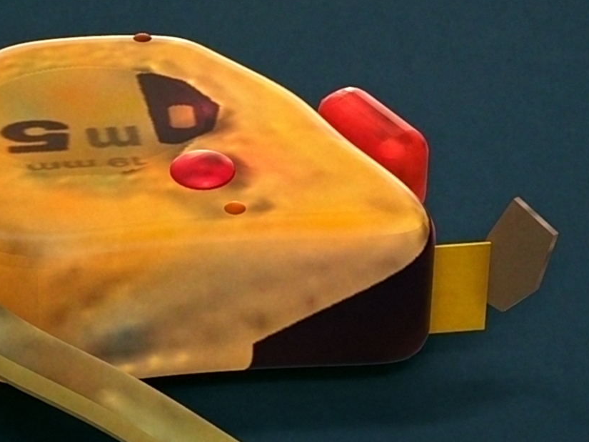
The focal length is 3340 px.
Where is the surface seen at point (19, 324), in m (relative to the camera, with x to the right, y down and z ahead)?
(-0.044, 0.016, 0.529)

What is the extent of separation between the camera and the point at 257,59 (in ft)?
2.072

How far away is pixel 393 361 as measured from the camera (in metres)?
0.552

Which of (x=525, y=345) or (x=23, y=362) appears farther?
(x=525, y=345)

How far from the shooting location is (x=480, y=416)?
0.550 m

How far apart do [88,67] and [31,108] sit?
0.015m

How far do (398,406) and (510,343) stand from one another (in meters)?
0.026

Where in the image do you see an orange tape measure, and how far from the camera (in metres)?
[82, 240], 0.531 metres

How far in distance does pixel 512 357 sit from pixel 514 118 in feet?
0.229

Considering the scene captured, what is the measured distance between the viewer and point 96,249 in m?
0.530

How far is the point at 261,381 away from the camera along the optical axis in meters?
0.556

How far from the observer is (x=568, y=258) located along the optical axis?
585 mm

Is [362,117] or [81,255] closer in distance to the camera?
[81,255]

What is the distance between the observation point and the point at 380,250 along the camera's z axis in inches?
21.10

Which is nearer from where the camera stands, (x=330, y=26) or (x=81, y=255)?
(x=81, y=255)

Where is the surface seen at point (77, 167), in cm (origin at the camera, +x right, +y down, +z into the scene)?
(-3.5, -0.9, 54.5)

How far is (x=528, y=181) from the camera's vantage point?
1.977 feet

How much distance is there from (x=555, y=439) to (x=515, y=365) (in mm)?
20
